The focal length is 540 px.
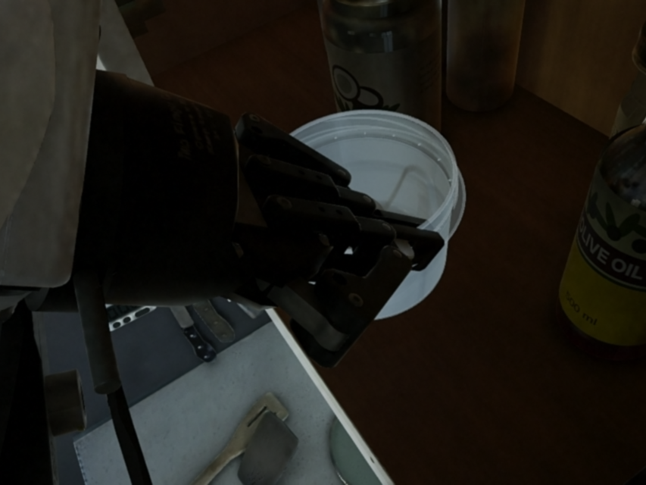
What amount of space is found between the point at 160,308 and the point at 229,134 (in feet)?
2.356

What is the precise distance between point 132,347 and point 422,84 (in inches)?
26.49

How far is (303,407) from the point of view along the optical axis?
0.900 meters

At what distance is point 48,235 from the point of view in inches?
3.55

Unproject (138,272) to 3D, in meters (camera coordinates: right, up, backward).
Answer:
(-0.054, -0.009, -0.159)

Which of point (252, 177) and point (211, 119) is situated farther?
point (252, 177)

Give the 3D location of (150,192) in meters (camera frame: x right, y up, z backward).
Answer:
(-0.049, 0.014, -0.152)

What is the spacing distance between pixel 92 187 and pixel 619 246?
21.5 centimetres

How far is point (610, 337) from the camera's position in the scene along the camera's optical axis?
28.6 cm

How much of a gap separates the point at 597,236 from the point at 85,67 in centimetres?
22.9

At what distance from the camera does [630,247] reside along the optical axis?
0.773 ft

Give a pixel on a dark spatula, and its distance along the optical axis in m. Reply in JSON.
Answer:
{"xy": [270, 433], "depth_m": 0.828}

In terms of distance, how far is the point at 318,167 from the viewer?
0.252m

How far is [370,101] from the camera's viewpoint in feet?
1.265

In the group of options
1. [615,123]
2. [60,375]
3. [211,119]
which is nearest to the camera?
[211,119]

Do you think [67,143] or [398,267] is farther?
[398,267]

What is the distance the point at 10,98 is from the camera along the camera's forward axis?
0.084 m

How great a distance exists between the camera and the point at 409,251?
0.242 meters

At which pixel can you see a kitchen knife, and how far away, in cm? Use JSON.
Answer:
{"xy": [185, 320], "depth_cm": 86.8}
